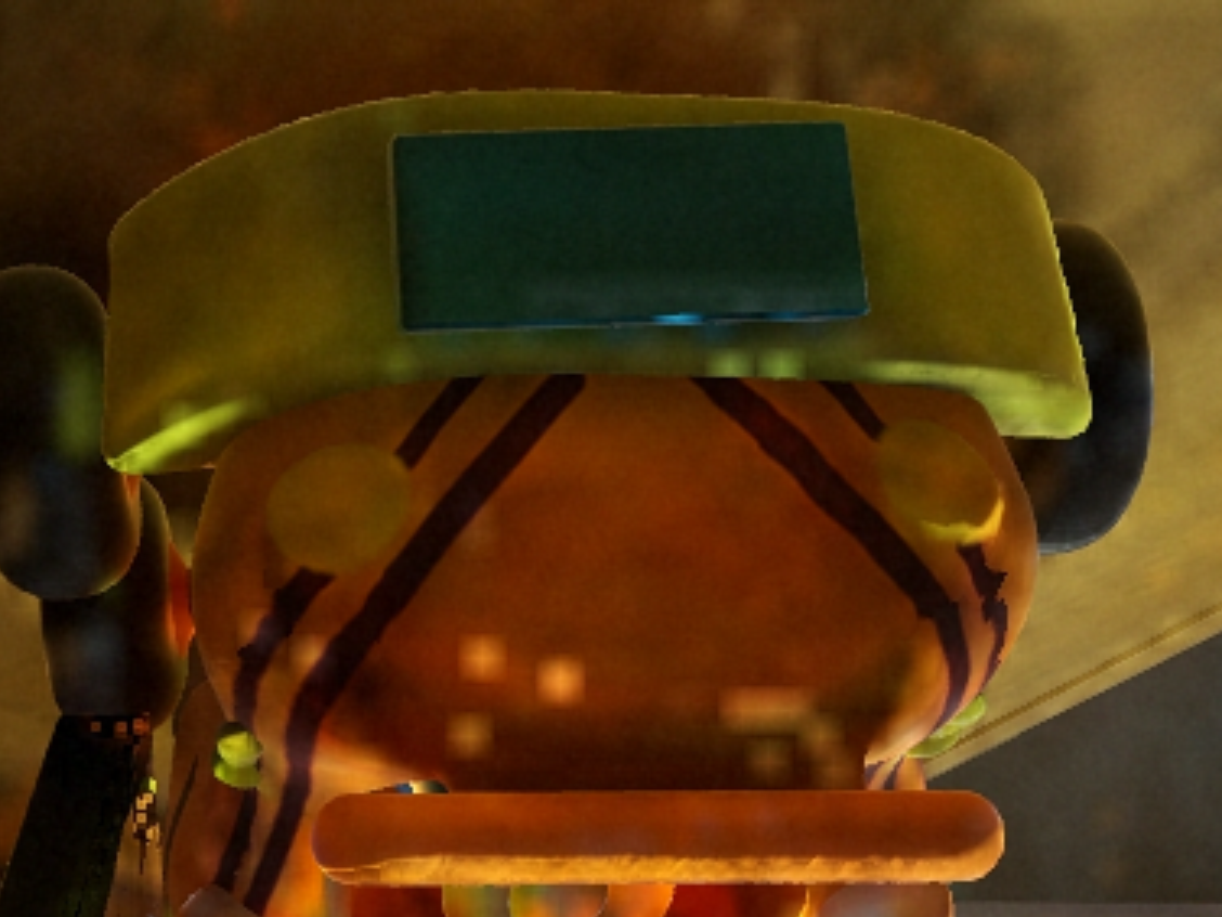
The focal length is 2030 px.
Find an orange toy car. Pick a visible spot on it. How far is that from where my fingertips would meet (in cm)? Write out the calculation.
Where the fingertips would meet: at (671, 750), depth: about 17.0 cm
Orange toy car: at (547, 840), depth: about 13.2 cm
Ahead = object depth - fingertip depth = 13.2 - 17.0 = -3.8 cm
Right of the fingertips: about -1.5 cm
Down from the fingertips: about 0.3 cm
Total distance = sqrt(ahead^2 + right^2 + down^2) = sqrt((-3.8)^2 + (-1.5)^2 + 0.3^2) = 4.1 cm
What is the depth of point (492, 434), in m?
0.138
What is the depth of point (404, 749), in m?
0.143
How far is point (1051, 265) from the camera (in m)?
0.152
